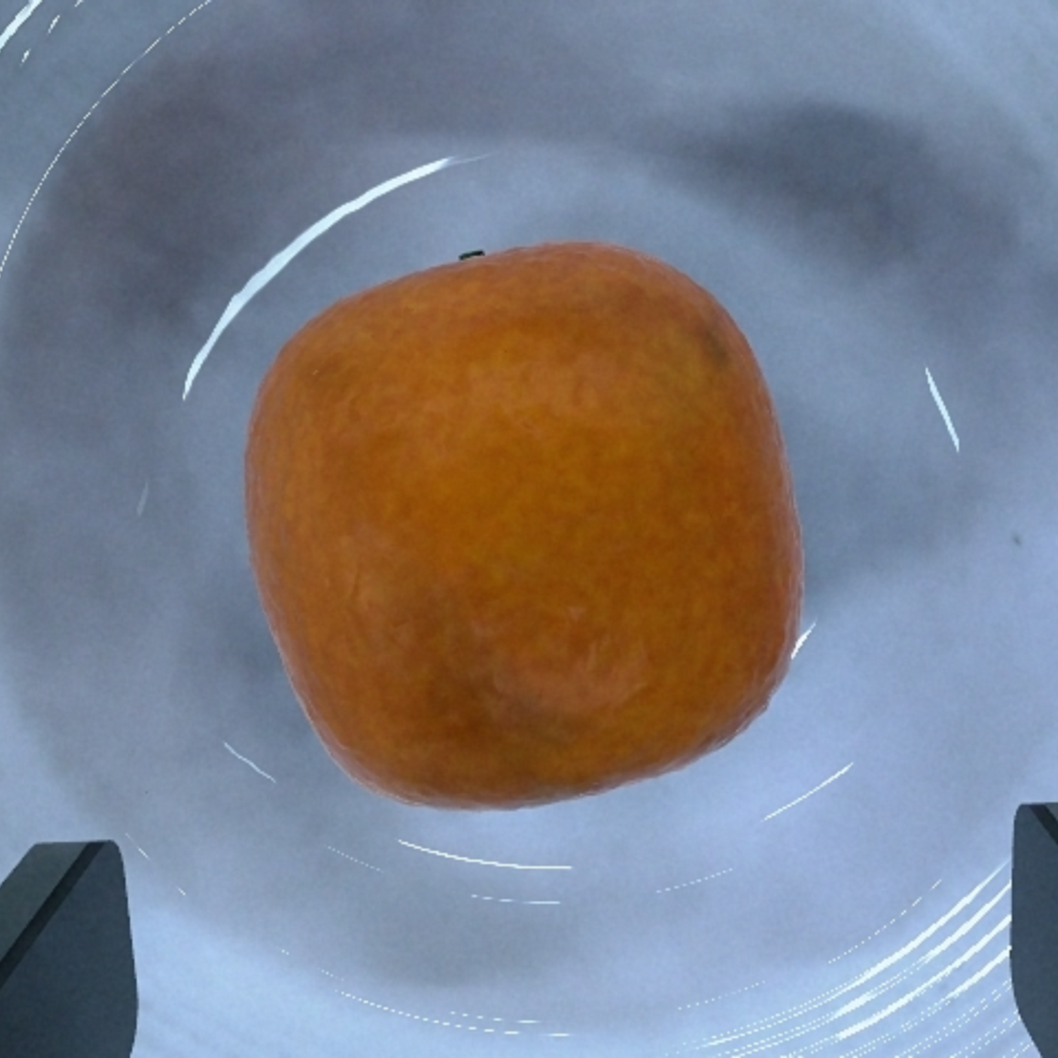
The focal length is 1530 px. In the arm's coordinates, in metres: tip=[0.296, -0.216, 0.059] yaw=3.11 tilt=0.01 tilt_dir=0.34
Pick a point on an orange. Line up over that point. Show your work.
Orange: at (523, 565)
Going straight down, the gripper lands at: (575, 783)
Gap right in the image ≈ -0.005 m
Gap up in the image ≈ 0.027 m
Image right, in the arm's axes = (cos(yaw), sin(yaw)) = (cos(3.11), sin(3.11)) = (-1.000, 0.032)
Image up, in the arm's axes = (-sin(yaw), cos(yaw)) = (-0.032, -1.000)
Move = gap right × image right + gap up × image up = -0.005 × (-1.000, 0.032) + 0.027 × (-0.032, -1.000) = (0.004, -0.027) m
New position = tip + move = (0.296, -0.216) + (0.004, -0.027) = (0.300, -0.243) m
Length of the move = √(0.004² + (-0.027)²) = 0.027 m
Lined up before the move (within 0.02 m)? 0.027 ≥ 0.02, so no
